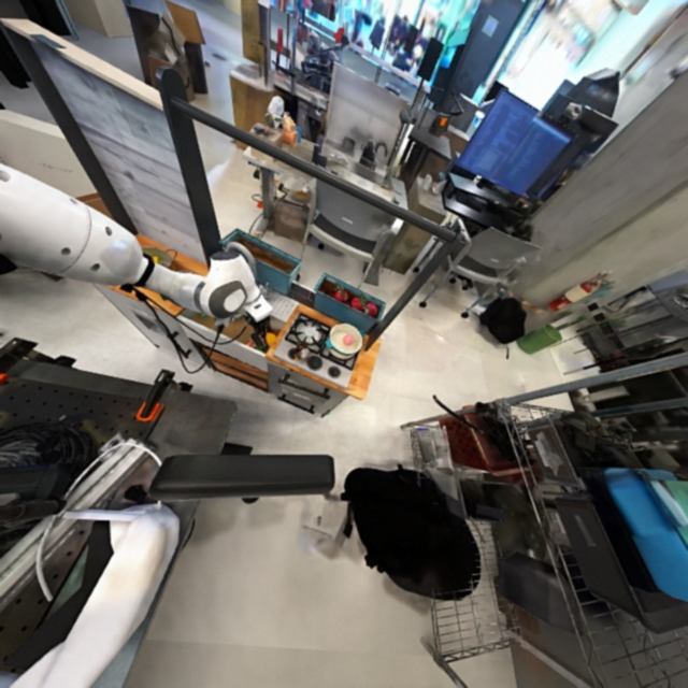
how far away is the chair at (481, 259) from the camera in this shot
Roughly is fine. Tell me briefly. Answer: Looks like 160 cm.
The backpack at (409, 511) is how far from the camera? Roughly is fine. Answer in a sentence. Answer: The camera is 98 cm from the backpack at (409, 511).
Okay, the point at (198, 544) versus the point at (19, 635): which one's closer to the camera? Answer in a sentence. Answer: The nearer one is the point at (19, 635).
